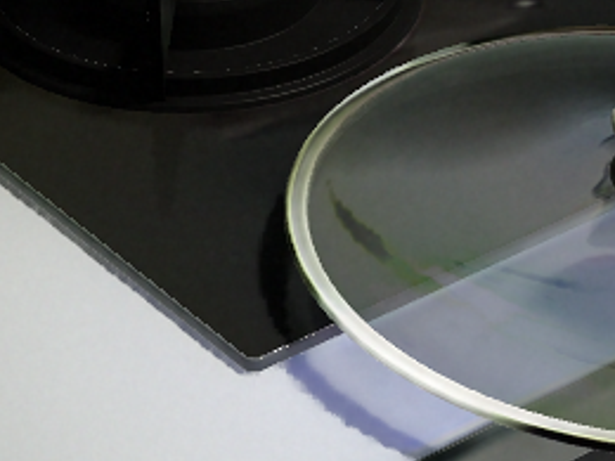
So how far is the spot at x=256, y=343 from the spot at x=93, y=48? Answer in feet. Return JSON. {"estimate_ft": 0.8}
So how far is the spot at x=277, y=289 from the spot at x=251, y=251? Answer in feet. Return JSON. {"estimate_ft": 0.1}
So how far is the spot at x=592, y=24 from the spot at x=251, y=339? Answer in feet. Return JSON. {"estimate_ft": 1.0}
